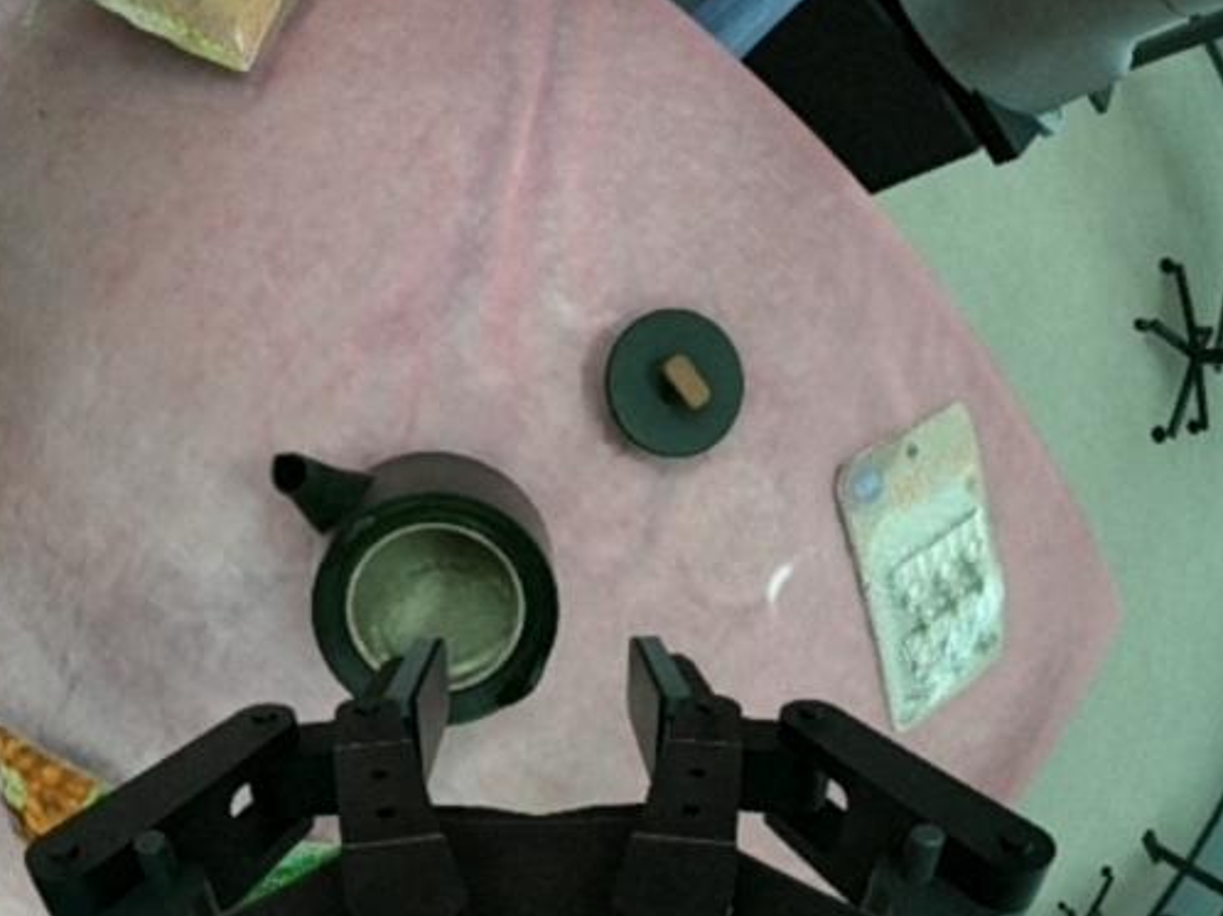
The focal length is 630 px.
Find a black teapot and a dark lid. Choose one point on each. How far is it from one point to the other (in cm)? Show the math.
Black teapot: pixel (386, 558), depth ≈ 24.1 cm
Dark lid: pixel (674, 389), depth ≈ 23.9 cm
Gap in the image plane ≈ 13.0 cm
Depth gap = 24.1 - 23.9 = 0.2 cm
Total distance = √(gap in the image plane² + depth gap²) = √(13.0² + 0.2²) = 13.0 cm
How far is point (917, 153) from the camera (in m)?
0.332
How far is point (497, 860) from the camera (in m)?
0.067
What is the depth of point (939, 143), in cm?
31.0
